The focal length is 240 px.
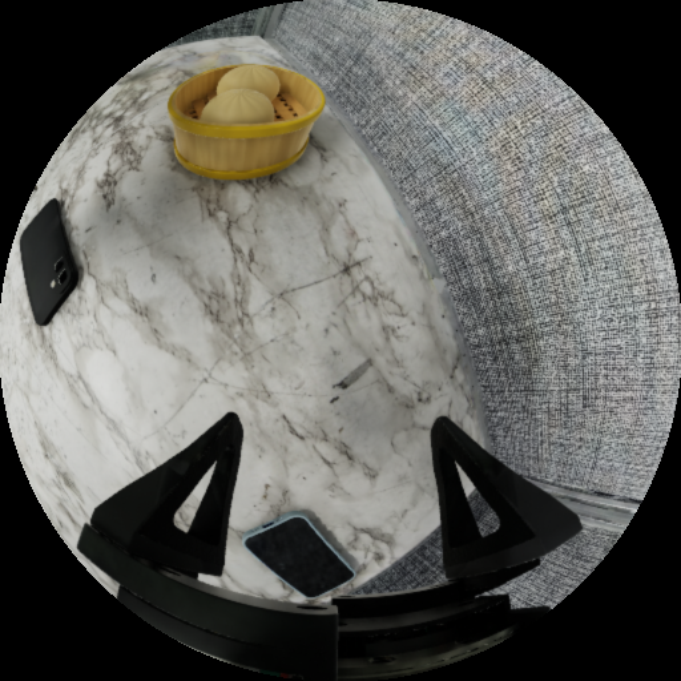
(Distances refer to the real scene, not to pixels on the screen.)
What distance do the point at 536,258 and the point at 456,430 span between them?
0.23 meters

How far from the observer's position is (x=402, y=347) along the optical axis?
0.24m

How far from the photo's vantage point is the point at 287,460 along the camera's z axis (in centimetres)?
19.0

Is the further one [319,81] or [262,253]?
[319,81]

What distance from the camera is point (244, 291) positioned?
18.6 cm

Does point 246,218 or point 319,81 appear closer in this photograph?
point 246,218

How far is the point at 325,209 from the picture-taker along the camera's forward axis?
221 mm

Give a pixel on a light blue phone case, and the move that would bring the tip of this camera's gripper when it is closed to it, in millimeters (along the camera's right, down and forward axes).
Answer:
(285, 518), offset (-51, 129, 74)

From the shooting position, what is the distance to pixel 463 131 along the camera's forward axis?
0.563 ft

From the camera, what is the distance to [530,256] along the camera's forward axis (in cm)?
19.2

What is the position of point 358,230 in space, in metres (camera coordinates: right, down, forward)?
(0.019, -0.118, 0.234)

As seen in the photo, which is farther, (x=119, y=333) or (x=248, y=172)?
(x=248, y=172)

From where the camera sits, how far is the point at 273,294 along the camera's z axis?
196 millimetres

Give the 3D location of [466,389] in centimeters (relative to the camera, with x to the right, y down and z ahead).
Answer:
(17.0, 6.6, 28.4)

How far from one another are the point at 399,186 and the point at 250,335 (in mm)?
290

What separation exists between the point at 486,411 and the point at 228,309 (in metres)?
0.39

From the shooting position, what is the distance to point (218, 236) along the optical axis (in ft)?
0.59

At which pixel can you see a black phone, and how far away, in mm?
[298,540], 174 mm

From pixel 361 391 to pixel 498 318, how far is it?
0.674ft
